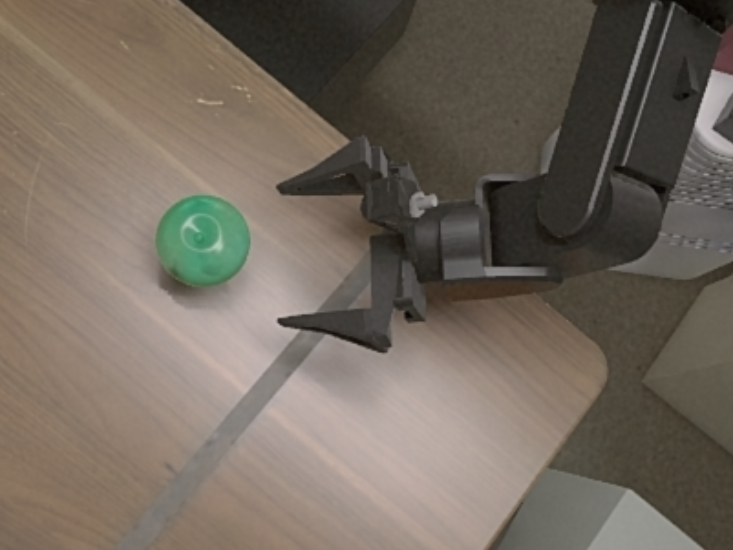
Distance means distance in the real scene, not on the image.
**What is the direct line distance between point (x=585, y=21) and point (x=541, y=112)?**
0.228 meters

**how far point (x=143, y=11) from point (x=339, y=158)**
0.254 meters

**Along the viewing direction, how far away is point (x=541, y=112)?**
1.772 meters

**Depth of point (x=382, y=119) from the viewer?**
1.719 meters

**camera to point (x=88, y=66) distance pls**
0.752 meters

